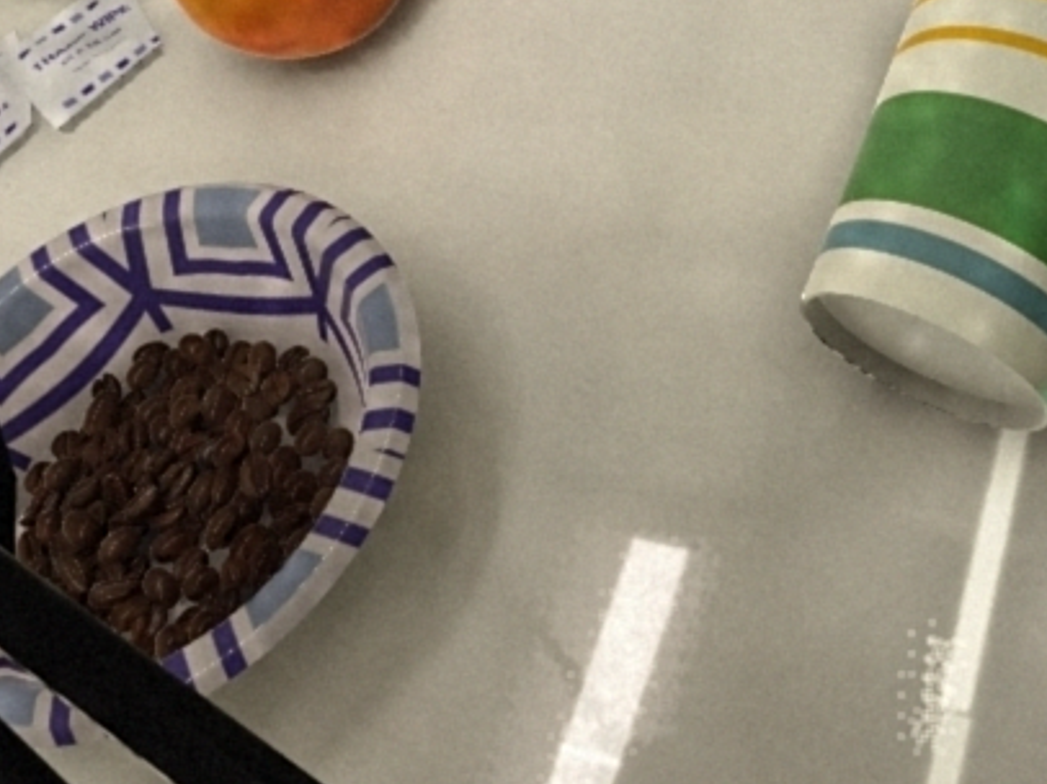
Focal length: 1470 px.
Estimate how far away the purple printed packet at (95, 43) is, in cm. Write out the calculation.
Actual size ≈ 4.9 cm
Edge pixels: (26, 95), (143, 8)
Apparent size = √((143 − 26)² + (95 − 8)²) = 146 px
Distance from the camera = focal length × actual size ÷ apparent size = 1470 × 4.9 ÷ 146 = 49.3 cm
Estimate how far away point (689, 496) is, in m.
0.35
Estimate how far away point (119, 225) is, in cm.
39.6
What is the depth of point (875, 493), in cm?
33.7
